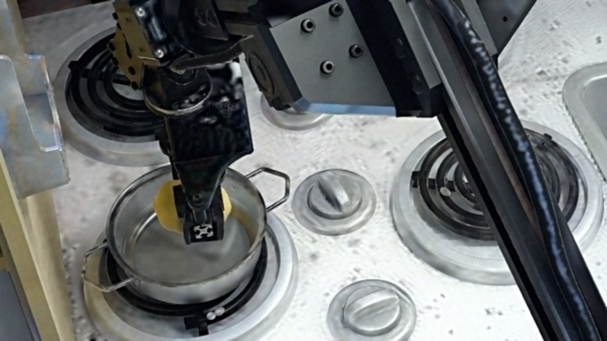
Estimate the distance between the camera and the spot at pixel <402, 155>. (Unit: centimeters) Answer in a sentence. The distance between the camera and the spot at pixel <402, 155> comes out to 103.1 centimeters.
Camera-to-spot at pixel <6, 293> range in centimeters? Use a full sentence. The distance from the camera to the spot at pixel <6, 293> is 79.6 centimeters.
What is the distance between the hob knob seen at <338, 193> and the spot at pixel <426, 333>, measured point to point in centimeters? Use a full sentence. The straight-line distance between the hob knob seen at <338, 193> and the spot at pixel <426, 333> is 11.1 centimeters.
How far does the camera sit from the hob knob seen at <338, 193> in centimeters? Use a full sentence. In camera coordinates, the hob knob seen at <338, 193> has a depth of 98.6 centimeters.
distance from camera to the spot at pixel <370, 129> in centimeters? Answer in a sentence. The distance between the camera and the spot at pixel <370, 129> comes out to 104.9 centimeters.
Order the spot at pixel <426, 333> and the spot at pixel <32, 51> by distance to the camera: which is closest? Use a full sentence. Weighing the spot at pixel <426, 333> against the spot at pixel <32, 51> for camera distance, the nearer is the spot at pixel <426, 333>.
